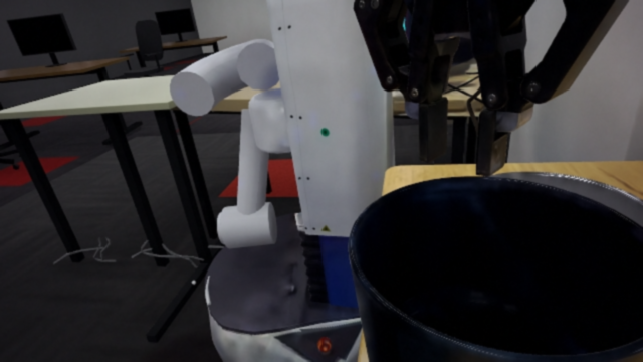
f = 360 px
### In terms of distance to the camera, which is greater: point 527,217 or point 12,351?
Point 12,351

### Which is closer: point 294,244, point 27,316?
Point 294,244

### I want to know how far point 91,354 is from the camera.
51.0 in

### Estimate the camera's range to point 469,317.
5.8 in

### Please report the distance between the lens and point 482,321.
5.8 in

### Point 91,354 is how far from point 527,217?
62.5 in

